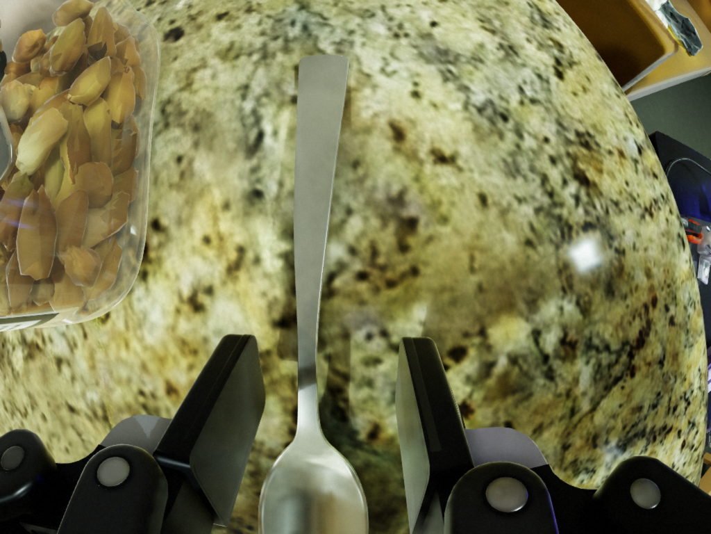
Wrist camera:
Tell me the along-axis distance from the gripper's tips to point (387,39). Approximately 5.0 centimeters
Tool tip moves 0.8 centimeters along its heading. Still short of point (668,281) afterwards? Yes
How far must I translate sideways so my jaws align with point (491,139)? 4.9 centimeters right
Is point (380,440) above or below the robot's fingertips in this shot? Below
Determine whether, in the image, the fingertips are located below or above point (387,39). Below
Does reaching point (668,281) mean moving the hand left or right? Right
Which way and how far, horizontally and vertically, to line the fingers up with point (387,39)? 1.7 centimeters right, 9.0 centimeters up
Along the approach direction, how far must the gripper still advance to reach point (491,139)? Approximately 3.6 centimeters
